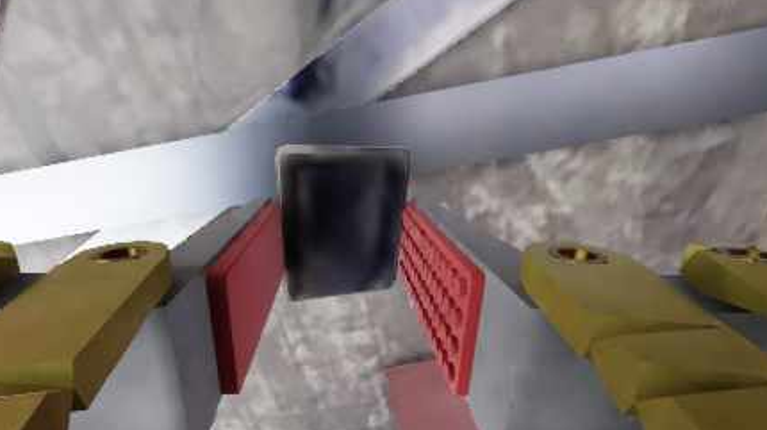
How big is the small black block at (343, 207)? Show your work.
True span: about 4.3 cm
Opposite edges: (343, 146), (343, 293)
Span in the image = 293 - 146 = 147 px
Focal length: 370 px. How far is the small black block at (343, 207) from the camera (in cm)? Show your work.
Depth = focal length * true span / span in the image = 370 * 4.3 / 147 = 10.8 cm
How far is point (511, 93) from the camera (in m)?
0.138
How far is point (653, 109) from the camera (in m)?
0.140
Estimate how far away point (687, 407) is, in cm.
1.9
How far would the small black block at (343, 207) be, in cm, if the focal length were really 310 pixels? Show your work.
Depth = focal length * true span / span in the image = 310 * 4.3 / 147 = 9.1 cm
